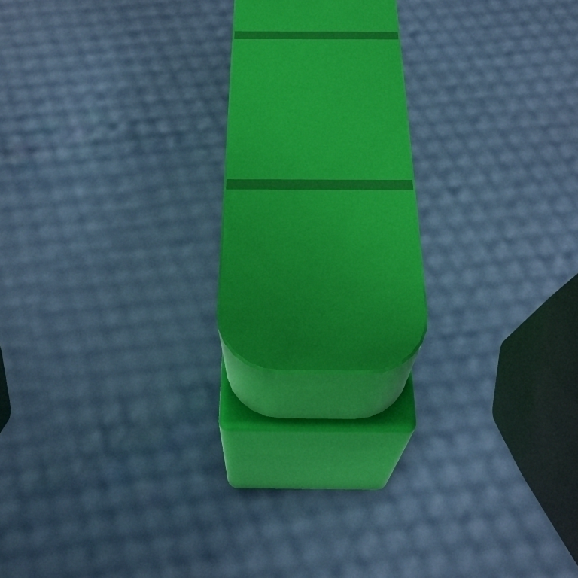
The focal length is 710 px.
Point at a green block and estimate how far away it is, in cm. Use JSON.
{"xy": [292, 111], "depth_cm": 11.7}
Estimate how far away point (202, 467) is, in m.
0.146
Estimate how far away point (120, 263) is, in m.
0.169
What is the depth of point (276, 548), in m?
0.139
